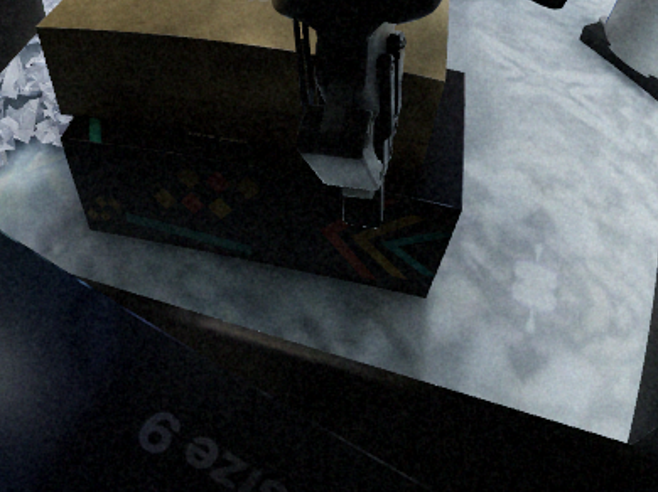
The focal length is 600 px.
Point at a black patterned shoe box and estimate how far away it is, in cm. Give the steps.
Pixel: (392, 251)
Opposite edges: (72, 177), (445, 253)
Apparent span = √((445 − 72)² + (253 − 177)²) = 381 px
Actual span ≈ 30.4 cm
Distance from the camera = focal length × actual span ÷ apparent span = 600 × 30.4 ÷ 381 = 47.9 cm
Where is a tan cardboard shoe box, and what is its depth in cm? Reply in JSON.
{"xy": [233, 101], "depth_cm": 39.8}
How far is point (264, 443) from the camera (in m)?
0.21
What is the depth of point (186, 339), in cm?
36.6
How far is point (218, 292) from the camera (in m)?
0.50
